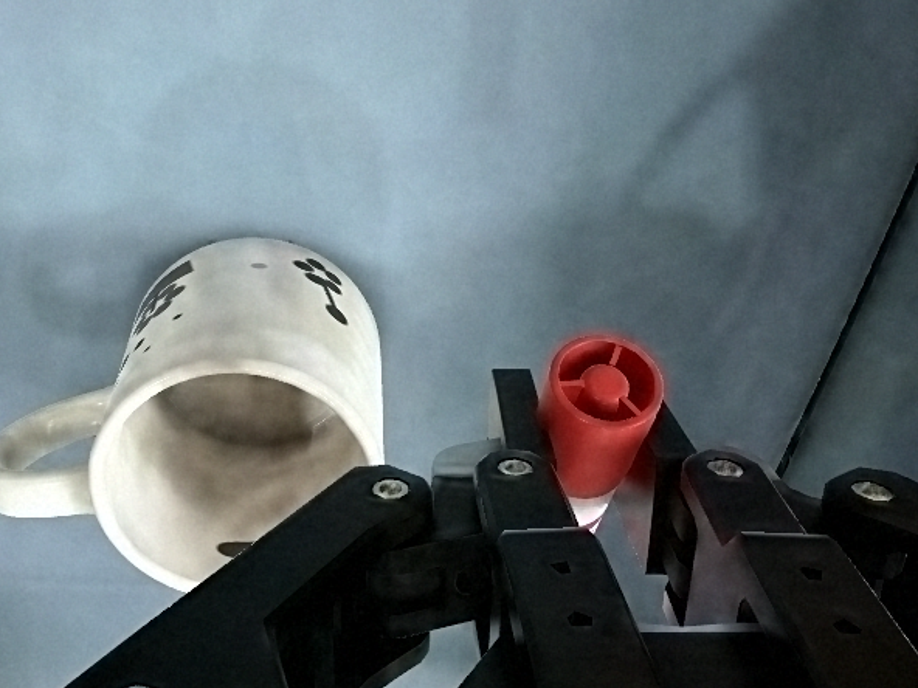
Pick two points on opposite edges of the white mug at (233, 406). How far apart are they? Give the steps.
True size ≈ 12.3 cm
Edge pixels: (103, 532), (357, 288)
Size in the image = sqrt((357 - 103)^2 + (532 - 288)^2) = 352 px
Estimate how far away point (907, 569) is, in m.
0.12
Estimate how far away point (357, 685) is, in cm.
11.7
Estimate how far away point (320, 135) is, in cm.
32.0
